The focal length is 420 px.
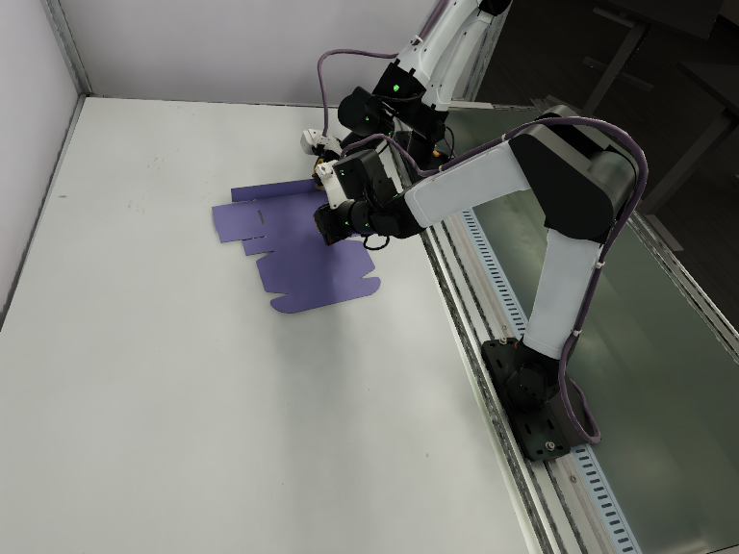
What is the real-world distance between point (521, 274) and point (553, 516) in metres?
0.443

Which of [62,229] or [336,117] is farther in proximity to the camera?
[336,117]

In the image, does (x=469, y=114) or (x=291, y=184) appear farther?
(x=469, y=114)

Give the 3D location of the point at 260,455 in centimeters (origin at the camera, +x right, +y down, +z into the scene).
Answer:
(-14.9, 24.4, 57.8)

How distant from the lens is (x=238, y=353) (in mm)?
664

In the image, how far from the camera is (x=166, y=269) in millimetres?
737

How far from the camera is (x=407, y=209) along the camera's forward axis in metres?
0.572

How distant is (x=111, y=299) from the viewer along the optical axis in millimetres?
685

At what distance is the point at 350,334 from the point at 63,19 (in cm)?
91.1

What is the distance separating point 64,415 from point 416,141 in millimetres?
824

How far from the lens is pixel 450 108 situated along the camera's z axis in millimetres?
1239

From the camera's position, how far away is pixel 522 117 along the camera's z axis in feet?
4.181

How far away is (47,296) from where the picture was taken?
26.38 inches

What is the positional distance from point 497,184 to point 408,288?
356mm

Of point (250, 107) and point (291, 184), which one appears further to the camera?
point (250, 107)

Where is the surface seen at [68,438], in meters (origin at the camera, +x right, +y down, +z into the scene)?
(-0.393, 0.211, 0.553)

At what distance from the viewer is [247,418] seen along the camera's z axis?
605 mm
